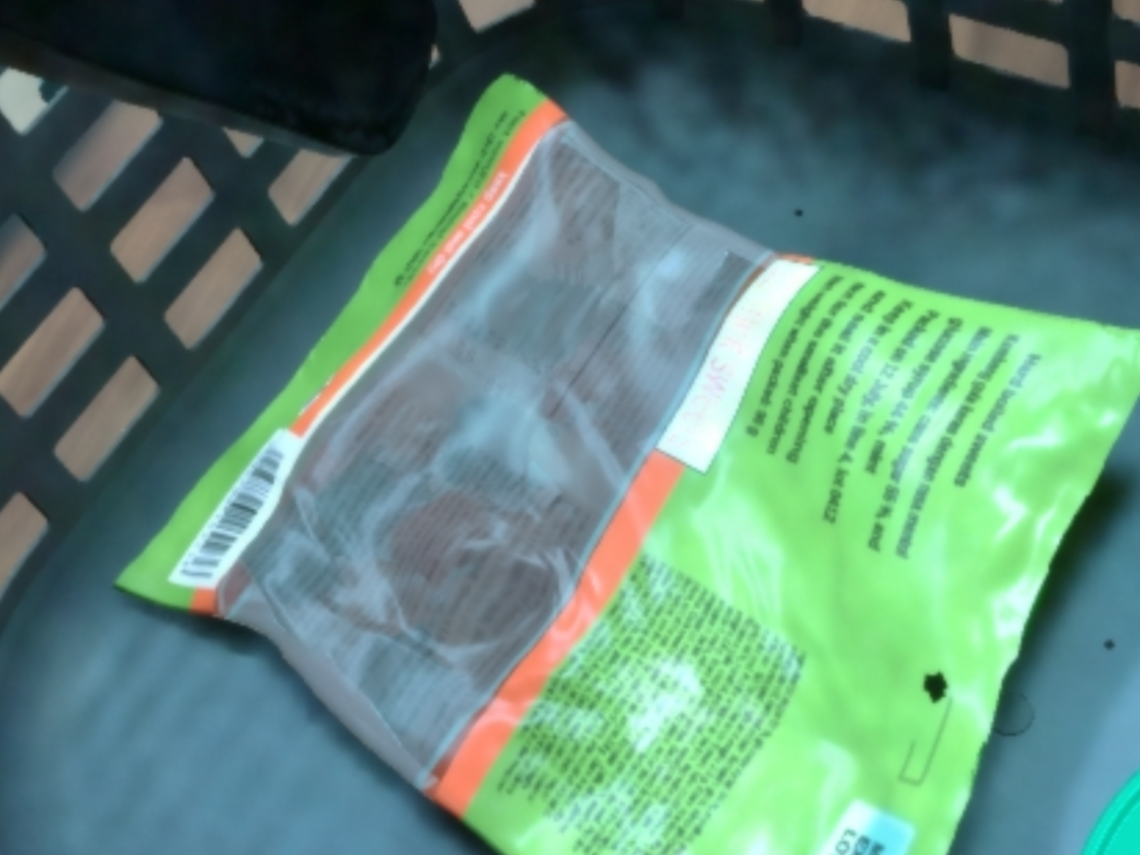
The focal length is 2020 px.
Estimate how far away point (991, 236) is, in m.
0.41
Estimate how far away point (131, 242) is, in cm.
51.9
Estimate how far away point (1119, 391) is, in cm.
34.4
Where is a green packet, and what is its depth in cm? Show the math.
Pixel: (715, 596)
Edges: (479, 838), (739, 235)
Size in the image = √((739 - 479)² + (838 - 235)²) = 657 px
Actual size ≈ 12.6 cm
Distance = focal length × actual size / size in the image = 2020 × 12.6 / 657 = 38.7 cm
